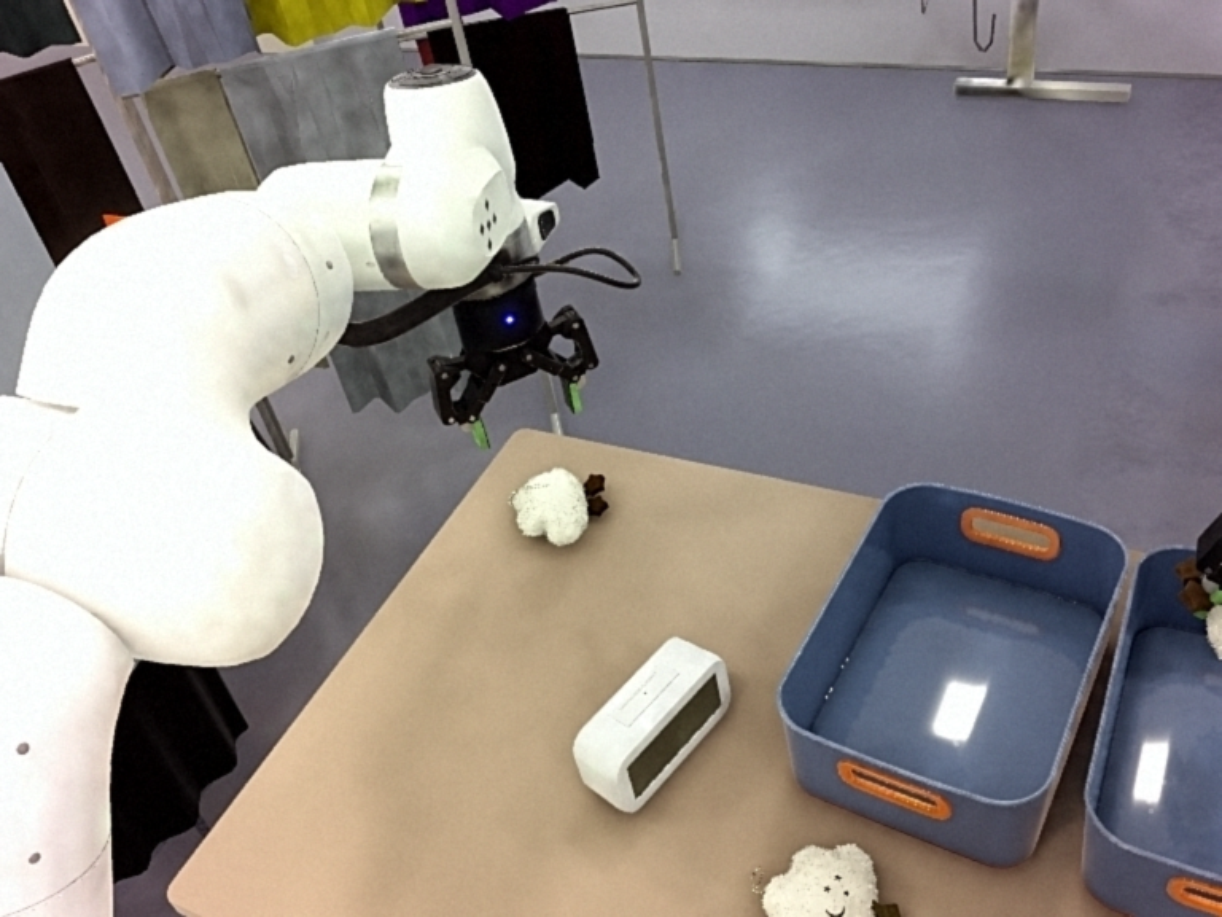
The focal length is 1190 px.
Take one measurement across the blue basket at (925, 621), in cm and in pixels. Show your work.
Actual span ≈ 20.5 cm
Edge pixels: (817, 614), (1083, 709)
Apparent span = √((1083 − 817)² + (709 − 614)²) = 282 px
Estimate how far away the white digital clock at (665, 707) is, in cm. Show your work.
Actual span ≈ 14.1 cm
Edge pixels: (592, 789), (713, 654)
Apparent span = √((713 − 592)² + (789 − 654)²) = 181 px
Depth = focal length × actual span / apparent span = 1190 × 14.1 / 181 = 92.7 cm
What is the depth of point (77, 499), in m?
0.506
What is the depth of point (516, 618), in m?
1.103
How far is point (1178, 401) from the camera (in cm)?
246.4
